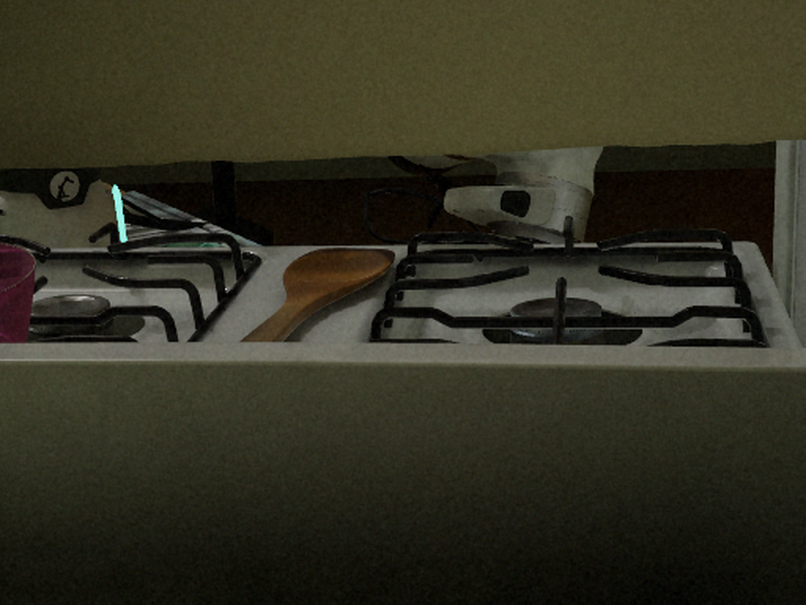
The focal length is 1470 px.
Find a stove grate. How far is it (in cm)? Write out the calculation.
Position in the image: (756, 331)
Endpoints: (395, 278), (747, 283)
Apparent size = sqrt((747 - 395)^2 + (283 - 278)^2) = 352 px
True size ≈ 20.8 cm
Depth = focal length * true size / apparent size = 1470 * 20.8 / 352 = 86.9 cm
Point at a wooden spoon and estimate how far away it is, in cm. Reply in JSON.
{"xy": [318, 273], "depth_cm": 100.8}
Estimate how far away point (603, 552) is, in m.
0.523
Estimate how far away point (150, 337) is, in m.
0.988
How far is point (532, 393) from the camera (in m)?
0.512
